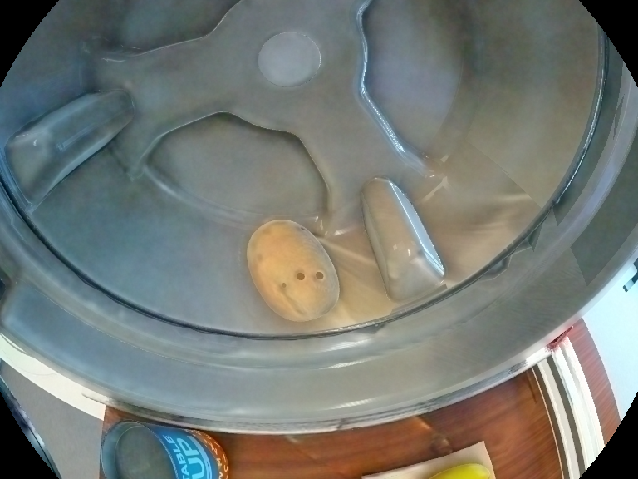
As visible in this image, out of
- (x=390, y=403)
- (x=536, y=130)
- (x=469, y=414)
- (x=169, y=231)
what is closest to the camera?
(x=536, y=130)

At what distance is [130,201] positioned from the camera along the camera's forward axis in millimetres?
110

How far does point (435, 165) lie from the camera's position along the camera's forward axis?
0.463 ft

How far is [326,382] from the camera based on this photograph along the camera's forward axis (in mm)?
112

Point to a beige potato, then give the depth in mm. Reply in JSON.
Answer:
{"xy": [305, 269], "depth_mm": 108}

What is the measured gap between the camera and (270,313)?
0.410 feet

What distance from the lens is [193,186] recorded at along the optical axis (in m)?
0.15

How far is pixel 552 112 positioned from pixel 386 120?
0.308ft

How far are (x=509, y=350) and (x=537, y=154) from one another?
0.302 ft

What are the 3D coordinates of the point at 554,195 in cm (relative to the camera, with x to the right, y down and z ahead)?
(10.1, -1.9, 6.8)

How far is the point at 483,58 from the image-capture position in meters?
0.09

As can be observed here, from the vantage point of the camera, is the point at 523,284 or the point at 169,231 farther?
the point at 169,231

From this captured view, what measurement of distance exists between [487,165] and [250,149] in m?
0.14

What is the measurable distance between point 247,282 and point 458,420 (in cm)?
21.3

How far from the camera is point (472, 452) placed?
0.12 meters

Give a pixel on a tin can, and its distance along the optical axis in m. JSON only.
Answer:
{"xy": [211, 461], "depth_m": 0.110}

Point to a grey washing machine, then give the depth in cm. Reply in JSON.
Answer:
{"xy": [261, 376], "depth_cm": 11.2}

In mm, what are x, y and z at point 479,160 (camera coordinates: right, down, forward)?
(91, -45, 112)

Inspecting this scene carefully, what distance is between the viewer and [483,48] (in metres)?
0.09

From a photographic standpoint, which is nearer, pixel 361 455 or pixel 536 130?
pixel 536 130
